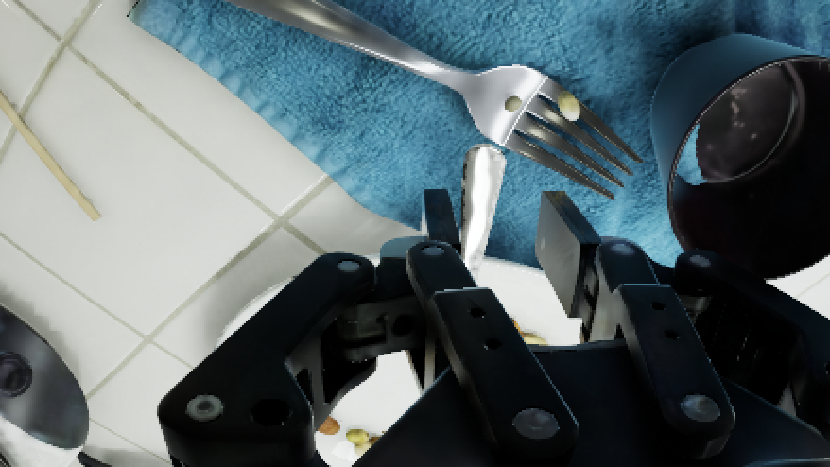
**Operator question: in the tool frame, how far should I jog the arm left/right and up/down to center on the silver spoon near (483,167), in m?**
0.001 left and 0.011 up

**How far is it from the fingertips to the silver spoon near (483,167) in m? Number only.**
0.019

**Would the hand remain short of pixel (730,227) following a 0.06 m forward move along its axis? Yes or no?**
No.

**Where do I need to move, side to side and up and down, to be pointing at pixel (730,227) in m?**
0.103 right and 0.017 down

